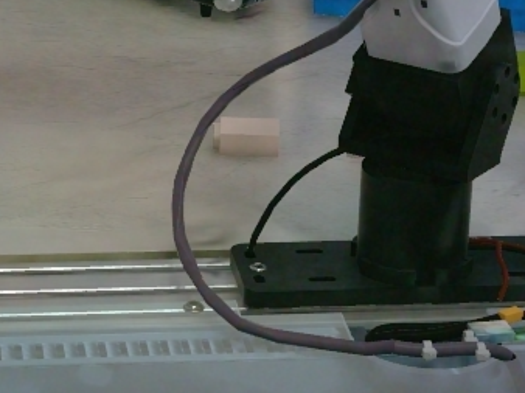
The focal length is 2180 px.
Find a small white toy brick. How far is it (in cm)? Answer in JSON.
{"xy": [257, 134], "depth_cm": 142.2}
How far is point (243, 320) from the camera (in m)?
1.17
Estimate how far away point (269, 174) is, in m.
1.40
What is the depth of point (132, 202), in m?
1.35
